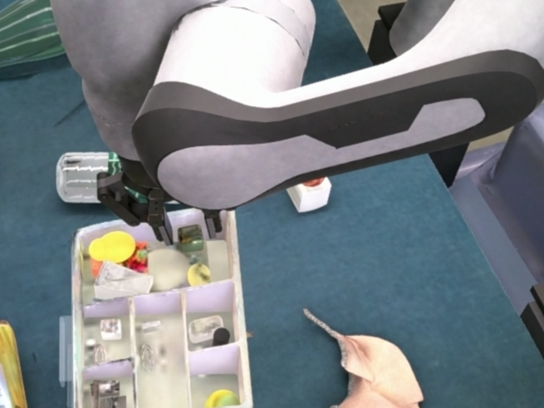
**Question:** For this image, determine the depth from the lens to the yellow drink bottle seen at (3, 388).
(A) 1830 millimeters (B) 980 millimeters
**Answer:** B

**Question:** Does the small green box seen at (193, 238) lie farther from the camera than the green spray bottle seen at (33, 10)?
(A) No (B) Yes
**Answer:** A

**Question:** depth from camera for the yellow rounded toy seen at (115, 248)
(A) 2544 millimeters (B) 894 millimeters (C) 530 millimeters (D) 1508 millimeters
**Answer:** B

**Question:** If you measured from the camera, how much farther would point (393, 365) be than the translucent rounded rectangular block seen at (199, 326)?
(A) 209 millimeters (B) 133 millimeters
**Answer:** A

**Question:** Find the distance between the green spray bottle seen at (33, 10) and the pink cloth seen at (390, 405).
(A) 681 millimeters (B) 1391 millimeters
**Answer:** A

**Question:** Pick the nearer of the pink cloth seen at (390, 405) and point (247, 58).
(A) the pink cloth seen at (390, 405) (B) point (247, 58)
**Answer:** B

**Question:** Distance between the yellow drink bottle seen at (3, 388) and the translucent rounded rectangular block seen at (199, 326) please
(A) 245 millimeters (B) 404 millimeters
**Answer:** A

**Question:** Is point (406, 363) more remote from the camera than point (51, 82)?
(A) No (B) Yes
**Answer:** A

